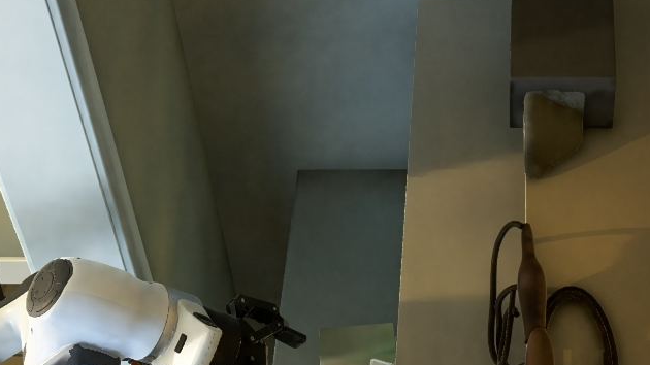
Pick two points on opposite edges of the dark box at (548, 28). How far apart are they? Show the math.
True span: about 11.8 cm
Opposite edges: (510, 28), (614, 28)
Apparent span = 614 - 510 = 104 px
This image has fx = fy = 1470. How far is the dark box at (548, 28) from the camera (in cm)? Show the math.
Distance = focal length * true span / apparent span = 1470 * 11.8 / 104 = 166.8 cm
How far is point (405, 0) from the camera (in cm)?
208.2
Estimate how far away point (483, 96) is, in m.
1.90
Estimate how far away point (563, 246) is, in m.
1.59
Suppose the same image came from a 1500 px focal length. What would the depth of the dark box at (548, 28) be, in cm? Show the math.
Distance = focal length * true span / apparent span = 1500 * 11.8 / 104 = 170.2 cm
